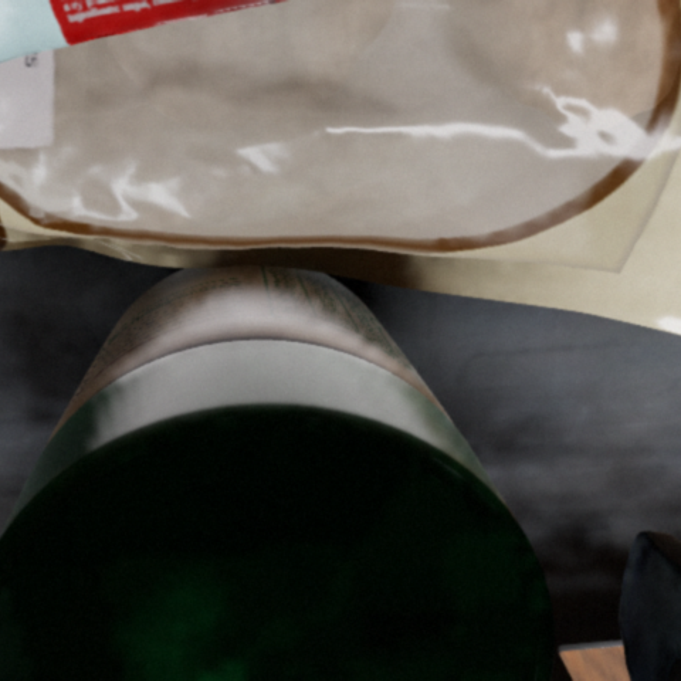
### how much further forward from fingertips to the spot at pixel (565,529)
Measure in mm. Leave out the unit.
66

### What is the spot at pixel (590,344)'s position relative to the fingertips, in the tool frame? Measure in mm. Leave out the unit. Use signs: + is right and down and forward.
(72, 0, 72)

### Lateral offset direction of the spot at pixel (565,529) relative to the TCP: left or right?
right

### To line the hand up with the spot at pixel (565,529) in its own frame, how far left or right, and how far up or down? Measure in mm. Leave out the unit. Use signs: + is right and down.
(73, 46)

